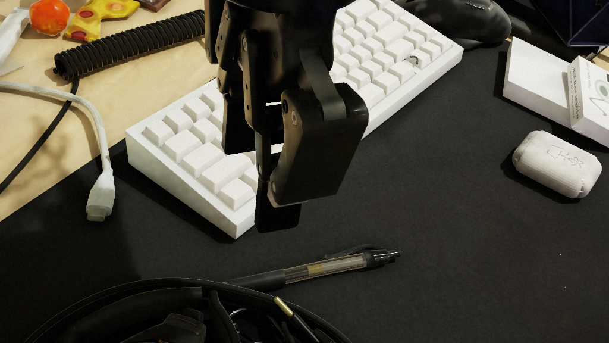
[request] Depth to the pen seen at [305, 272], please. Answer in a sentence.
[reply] Measured from the camera, the pen seen at [305, 272] is 46.0 cm away.
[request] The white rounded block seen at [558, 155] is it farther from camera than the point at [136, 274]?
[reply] yes
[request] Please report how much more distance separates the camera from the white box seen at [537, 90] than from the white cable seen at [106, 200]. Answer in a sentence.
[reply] Depth-wise, the white box seen at [537, 90] exceeds the white cable seen at [106, 200] by 13.9 cm.
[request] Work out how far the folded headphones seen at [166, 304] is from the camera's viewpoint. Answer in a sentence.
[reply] The folded headphones seen at [166, 304] has a depth from the camera of 40.4 cm.
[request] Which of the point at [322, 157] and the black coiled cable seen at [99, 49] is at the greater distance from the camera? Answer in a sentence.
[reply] Between the point at [322, 157] and the black coiled cable seen at [99, 49], the one lying at greater depth is the black coiled cable seen at [99, 49].
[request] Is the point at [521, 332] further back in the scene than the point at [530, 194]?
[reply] no
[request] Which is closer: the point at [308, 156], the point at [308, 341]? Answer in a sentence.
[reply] Comparing how far the point at [308, 156] and the point at [308, 341] are from the camera, the nearer is the point at [308, 156].
